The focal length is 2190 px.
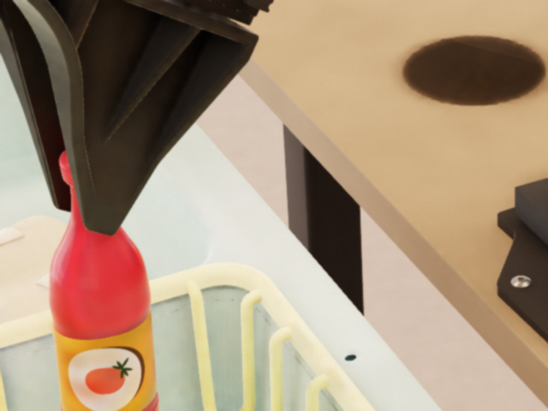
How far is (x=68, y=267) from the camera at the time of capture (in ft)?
2.274

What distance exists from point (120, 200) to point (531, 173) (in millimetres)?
403

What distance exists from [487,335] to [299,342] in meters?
0.241

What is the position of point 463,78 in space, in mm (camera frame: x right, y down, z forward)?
(98, -66, 1130)

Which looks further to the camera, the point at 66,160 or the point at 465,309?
the point at 465,309

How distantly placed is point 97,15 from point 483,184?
16.88 inches

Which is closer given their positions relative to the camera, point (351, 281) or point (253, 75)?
point (253, 75)

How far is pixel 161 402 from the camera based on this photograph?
792 mm

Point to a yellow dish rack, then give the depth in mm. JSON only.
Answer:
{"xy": [322, 367], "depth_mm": 727}

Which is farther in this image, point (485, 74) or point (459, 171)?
point (485, 74)

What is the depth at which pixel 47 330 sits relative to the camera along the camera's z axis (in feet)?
2.492

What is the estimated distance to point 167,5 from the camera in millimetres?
635

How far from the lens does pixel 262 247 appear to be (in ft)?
2.634

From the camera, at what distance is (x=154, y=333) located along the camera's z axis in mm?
779

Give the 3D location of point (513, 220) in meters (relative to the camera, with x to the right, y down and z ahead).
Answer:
(0.109, 0.007, 1.003)

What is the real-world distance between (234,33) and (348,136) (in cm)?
43.3

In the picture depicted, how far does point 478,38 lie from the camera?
45.93 inches

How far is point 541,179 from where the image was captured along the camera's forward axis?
3.421 ft
